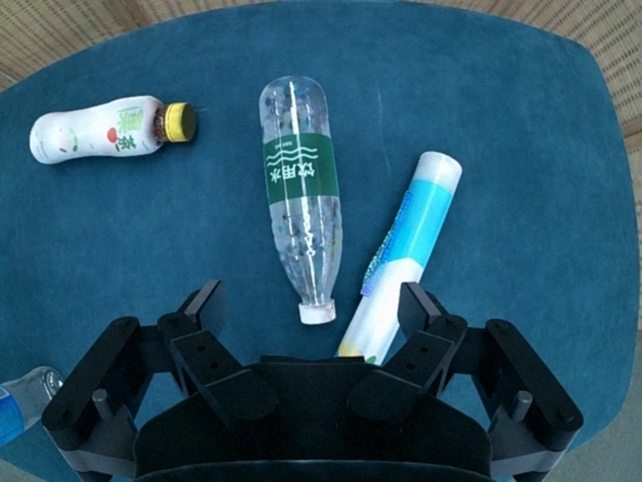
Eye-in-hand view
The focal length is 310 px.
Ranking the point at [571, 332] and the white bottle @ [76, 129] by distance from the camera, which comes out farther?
the point at [571, 332]
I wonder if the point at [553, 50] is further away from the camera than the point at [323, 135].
yes
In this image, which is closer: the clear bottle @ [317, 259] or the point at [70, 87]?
the clear bottle @ [317, 259]
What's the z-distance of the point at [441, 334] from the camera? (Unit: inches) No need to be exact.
4 inches
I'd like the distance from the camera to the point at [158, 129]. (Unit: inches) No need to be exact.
11 inches
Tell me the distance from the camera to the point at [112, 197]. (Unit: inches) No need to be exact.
12 inches
